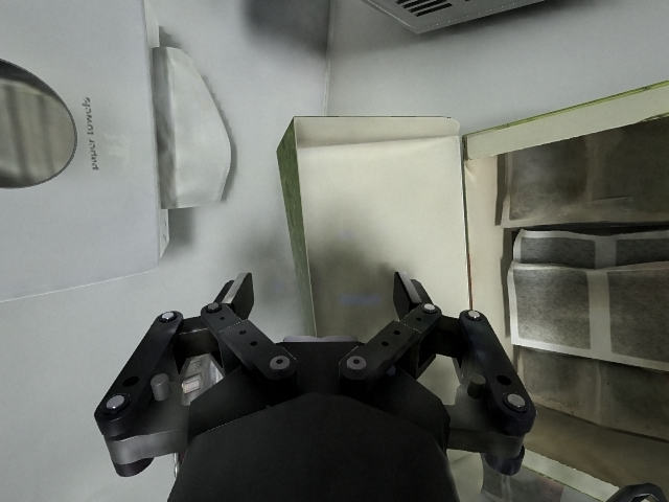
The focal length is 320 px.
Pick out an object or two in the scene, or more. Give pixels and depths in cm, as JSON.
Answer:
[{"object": "paper towel", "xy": [201, 164], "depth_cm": 33.2}]

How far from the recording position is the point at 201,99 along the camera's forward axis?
0.313 meters

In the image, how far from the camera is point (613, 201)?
220 millimetres

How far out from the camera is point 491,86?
0.330 metres

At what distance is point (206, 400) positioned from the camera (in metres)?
0.105

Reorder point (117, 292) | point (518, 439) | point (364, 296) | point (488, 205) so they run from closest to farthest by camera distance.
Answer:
point (518, 439) < point (364, 296) < point (488, 205) < point (117, 292)

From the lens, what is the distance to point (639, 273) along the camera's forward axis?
220 millimetres

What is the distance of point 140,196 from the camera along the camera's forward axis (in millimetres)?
256

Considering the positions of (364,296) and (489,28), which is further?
(489,28)

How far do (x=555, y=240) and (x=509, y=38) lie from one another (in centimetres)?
20.7

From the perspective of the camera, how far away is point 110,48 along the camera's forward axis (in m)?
0.221

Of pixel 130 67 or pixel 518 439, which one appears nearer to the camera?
pixel 518 439

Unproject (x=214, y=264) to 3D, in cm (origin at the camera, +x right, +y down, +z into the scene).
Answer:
(-17.0, 1.9, 45.5)

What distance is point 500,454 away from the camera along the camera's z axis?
0.100m

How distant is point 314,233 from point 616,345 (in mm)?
235

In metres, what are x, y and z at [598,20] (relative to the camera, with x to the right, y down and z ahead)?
(0.219, -0.191, 0.266)

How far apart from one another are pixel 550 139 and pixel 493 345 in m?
0.144

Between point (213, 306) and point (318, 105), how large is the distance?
0.438 meters
